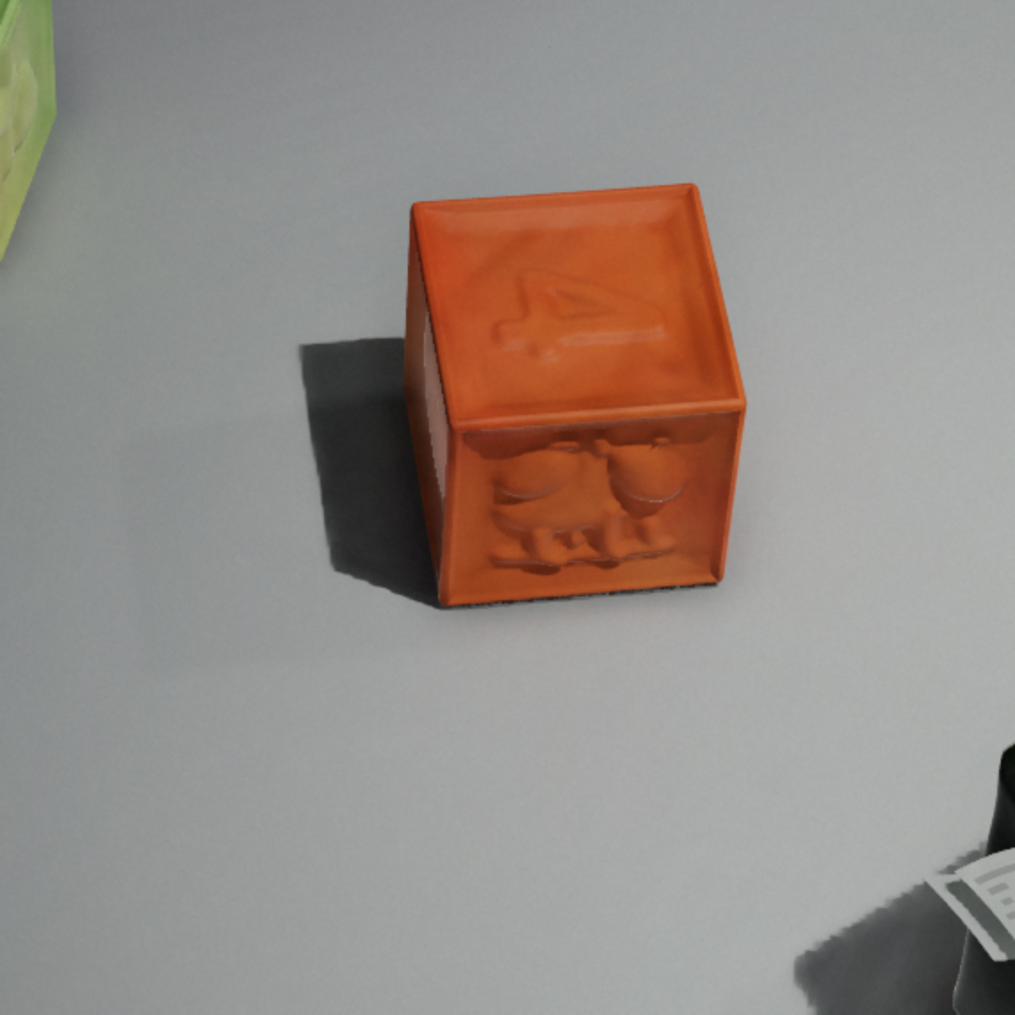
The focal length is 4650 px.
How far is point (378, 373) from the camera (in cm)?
89.4
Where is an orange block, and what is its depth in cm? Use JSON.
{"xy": [593, 403], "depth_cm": 82.6}
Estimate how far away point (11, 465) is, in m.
0.87
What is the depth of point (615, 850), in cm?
83.0
